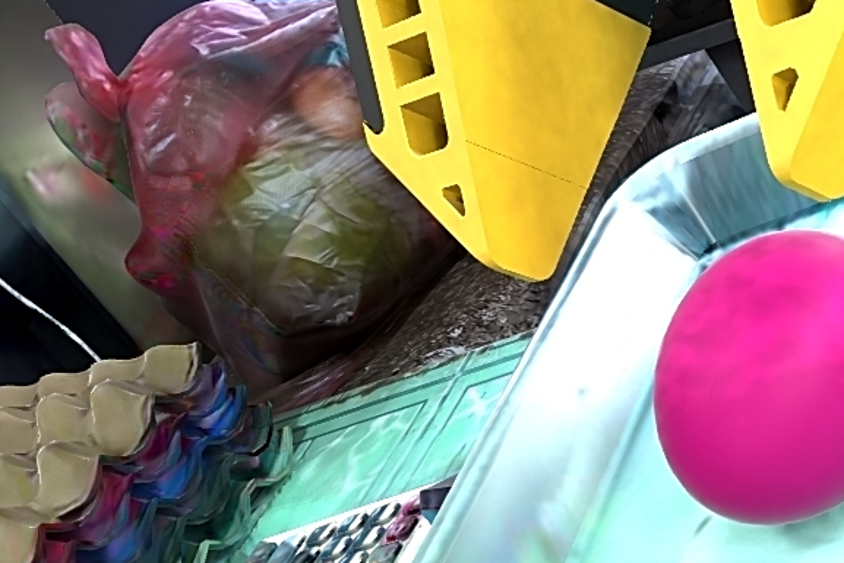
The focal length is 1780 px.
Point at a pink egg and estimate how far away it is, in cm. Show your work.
Pixel: (816, 410)
Edges: (791, 229), (791, 523)
Size in pixels = 523 − 229 = 294 px
Actual size ≈ 4.8 cm
Depth = focal length × actual size ÷ size in pixels = 1780 × 4.8 ÷ 294 = 29.1 cm
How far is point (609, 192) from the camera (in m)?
1.250
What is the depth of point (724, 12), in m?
1.107
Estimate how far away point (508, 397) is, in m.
0.365
